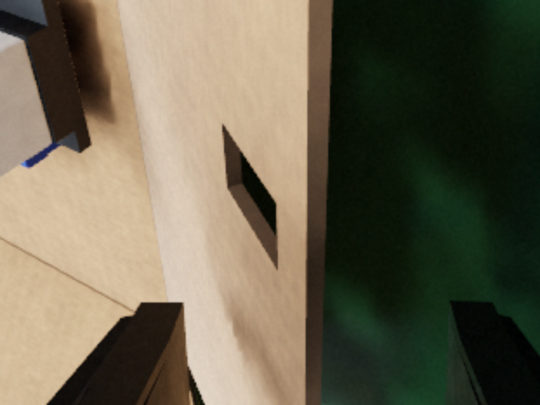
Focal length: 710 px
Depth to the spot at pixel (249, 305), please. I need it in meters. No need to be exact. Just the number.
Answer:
0.12
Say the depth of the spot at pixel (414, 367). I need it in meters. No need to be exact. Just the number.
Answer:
0.17
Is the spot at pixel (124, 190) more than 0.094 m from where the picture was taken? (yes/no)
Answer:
Yes
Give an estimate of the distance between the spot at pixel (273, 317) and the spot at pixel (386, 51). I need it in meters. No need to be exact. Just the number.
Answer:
0.05
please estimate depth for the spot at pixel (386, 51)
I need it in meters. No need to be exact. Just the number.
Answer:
0.12
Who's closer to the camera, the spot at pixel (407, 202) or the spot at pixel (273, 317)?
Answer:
spot at pixel (273, 317)
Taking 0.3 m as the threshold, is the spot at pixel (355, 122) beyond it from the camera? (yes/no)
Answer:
No
